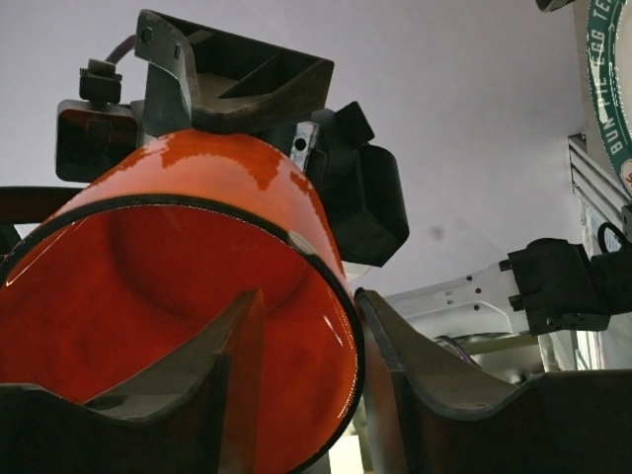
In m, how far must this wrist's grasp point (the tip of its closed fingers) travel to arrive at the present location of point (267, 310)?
0.071

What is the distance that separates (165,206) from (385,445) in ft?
0.409

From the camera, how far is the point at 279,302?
0.211 metres

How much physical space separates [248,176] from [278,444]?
7.6 cm

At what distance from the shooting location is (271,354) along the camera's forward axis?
0.190m

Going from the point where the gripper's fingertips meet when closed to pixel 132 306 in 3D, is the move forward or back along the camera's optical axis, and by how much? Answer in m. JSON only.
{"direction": "forward", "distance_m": 0.054}

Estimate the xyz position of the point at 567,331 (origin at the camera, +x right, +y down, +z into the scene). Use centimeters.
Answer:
(53.5, 20.1, 113.7)

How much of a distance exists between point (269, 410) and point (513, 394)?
0.134 m

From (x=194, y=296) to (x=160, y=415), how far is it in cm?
14.7

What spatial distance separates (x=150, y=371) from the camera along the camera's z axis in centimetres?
9.0

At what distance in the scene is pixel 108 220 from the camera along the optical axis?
19.1 cm

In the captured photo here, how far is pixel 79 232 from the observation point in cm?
16.2

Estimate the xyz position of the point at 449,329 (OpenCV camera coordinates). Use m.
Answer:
(0.138, 0.095, 0.551)

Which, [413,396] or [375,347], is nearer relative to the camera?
[413,396]

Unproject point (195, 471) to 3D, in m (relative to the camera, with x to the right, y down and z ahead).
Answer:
(-0.018, 0.035, 0.081)

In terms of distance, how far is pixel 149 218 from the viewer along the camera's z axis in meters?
0.195

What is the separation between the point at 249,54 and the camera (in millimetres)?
238

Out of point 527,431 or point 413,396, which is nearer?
point 527,431

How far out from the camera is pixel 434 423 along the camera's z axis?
69mm

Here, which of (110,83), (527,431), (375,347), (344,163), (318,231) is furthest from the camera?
(344,163)

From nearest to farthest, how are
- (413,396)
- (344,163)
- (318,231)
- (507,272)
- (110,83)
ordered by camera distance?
(413,396) < (318,231) < (110,83) < (344,163) < (507,272)

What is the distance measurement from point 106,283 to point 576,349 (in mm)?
1144

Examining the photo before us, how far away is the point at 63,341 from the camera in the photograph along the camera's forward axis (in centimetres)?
15.6

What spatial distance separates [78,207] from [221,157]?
0.044 metres

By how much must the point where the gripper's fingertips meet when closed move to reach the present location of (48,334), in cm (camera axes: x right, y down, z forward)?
(-7.1, 1.4, 0.4)

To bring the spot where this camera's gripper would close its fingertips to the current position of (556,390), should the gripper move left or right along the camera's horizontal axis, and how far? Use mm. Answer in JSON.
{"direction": "right", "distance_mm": 19}

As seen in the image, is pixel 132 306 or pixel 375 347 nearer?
pixel 375 347
